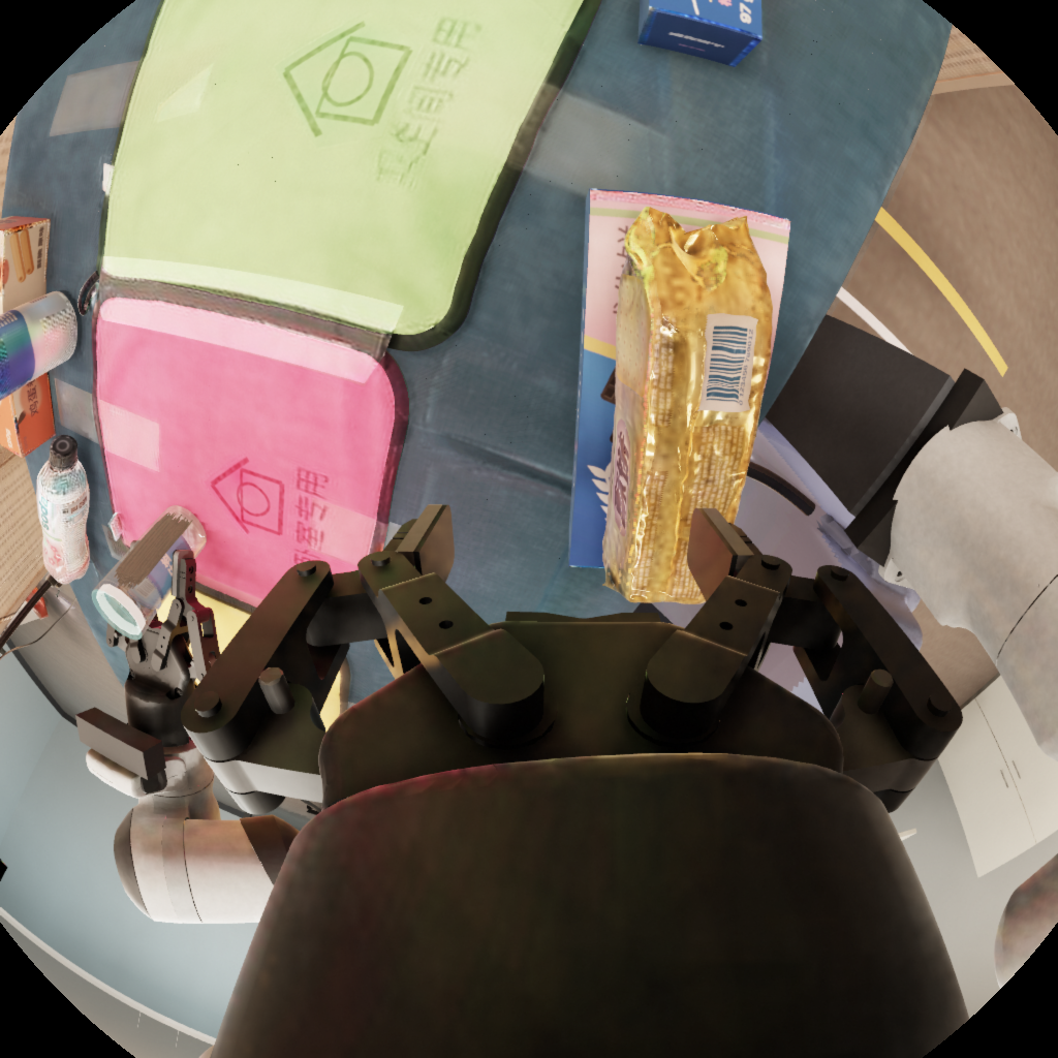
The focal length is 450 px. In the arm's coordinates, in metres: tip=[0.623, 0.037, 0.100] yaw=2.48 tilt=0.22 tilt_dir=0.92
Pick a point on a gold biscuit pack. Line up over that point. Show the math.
Gold biscuit pack: pixel (692, 285)
Where the gripper would land: (564, 395)
Offset right in the image ≈ 0.044 m
Offset up in the image ≈ 0.077 m
Image right, in the arm's axes = (cos(yaw), sin(yaw)) = (cos(2.48), sin(2.48)) = (-0.789, 0.614)
Image up, in the arm's axes = (-sin(yaw), cos(yaw)) = (-0.614, -0.789)
Move = offset right × image right + offset up × image up = 0.044 × (-0.789, 0.614) + 0.077 × (-0.614, -0.789) = (-0.082, -0.034) m
Target = tip + move = (0.623, 0.037) + (-0.082, -0.034) = (0.541, 0.003) m
Length of the move = √((-0.082)² + (-0.034)²) = 0.089 m
Lined up before the move (within 0.02 m)? 0.089 ≥ 0.02, so no
